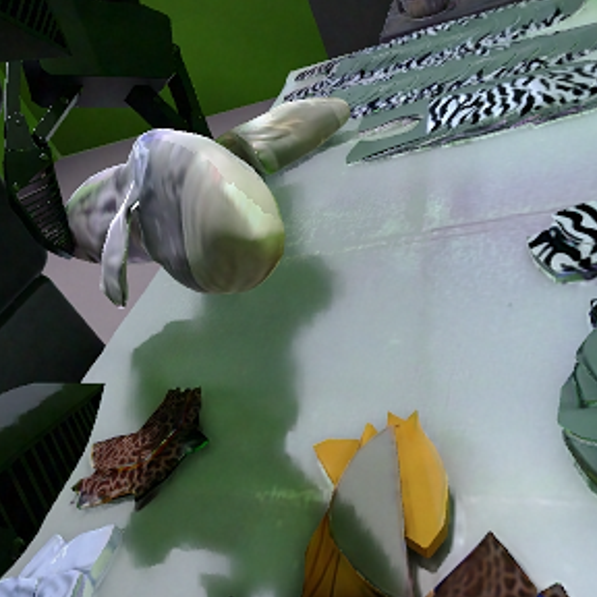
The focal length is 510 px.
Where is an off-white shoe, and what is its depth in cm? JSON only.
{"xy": [212, 214], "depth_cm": 18.8}
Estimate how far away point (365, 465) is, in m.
0.319
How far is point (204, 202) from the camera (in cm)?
19.1
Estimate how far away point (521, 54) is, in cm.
78.3
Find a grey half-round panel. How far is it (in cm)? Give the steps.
Position in the image: (359, 525)
Endpoints: (329, 524), (403, 514)
Size in the image = sqrt((403 - 329)^2 + (524 - 514)^2) = 75 px
True size ≈ 4.4 cm
Depth = focal length * true size / size in the image = 510 * 4.4 / 75 = 29.9 cm
